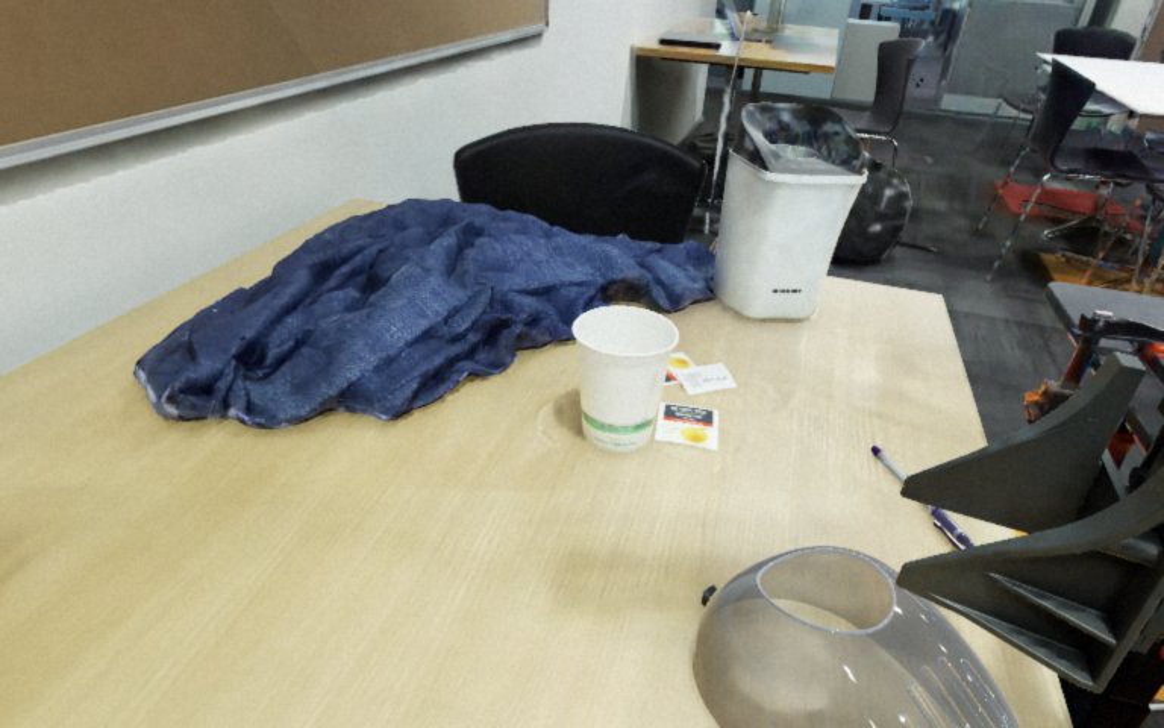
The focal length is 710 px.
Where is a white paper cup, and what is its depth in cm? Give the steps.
Pixel: (635, 351)
Opposite edges: (625, 306), (625, 451)
Apparent span = 451 - 306 = 145 px
Real span ≈ 12.9 cm
Depth = focal length · real span / apparent span = 710 · 12.9 / 145 = 63.2 cm
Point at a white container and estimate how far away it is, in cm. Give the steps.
Pixel: (784, 158)
Opposite edges: (777, 318), (805, 104)
Apparent span = √((805 - 777)² + (318 - 104)²) = 216 px
Real span ≈ 25.6 cm
Depth = focal length · real span / apparent span = 710 · 25.6 / 216 = 84.1 cm
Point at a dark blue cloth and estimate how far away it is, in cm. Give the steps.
Pixel: (458, 279)
Opposite edges: (150, 402), (593, 235)
Apparent span = √((593 - 150)² + (402 - 235)²) = 473 px
Real span ≈ 49.7 cm
Depth = focal length · real span / apparent span = 710 · 49.7 / 473 = 74.6 cm
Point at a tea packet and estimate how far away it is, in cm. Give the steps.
Pixel: (704, 433)
Opposite edges: (657, 420), (718, 430)
Apparent span = √((718 - 657)² + (430 - 420)²) = 62 px
Real span ≈ 5.6 cm
Depth = focal length · real span / apparent span = 710 · 5.6 / 62 = 64.1 cm
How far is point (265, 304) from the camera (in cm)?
69.8
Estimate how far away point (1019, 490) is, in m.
0.36
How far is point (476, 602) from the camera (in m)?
0.48
